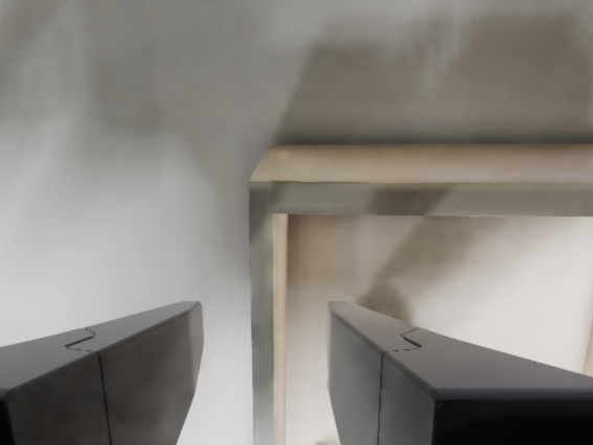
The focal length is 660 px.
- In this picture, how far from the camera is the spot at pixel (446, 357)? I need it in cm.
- around 7.9 cm
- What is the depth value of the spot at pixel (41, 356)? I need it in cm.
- around 8.0 cm
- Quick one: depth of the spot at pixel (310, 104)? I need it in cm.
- around 15.8 cm
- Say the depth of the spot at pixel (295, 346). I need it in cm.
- around 17.9 cm
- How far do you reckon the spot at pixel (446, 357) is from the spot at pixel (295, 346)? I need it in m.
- around 0.103 m
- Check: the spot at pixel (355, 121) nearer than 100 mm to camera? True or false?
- false
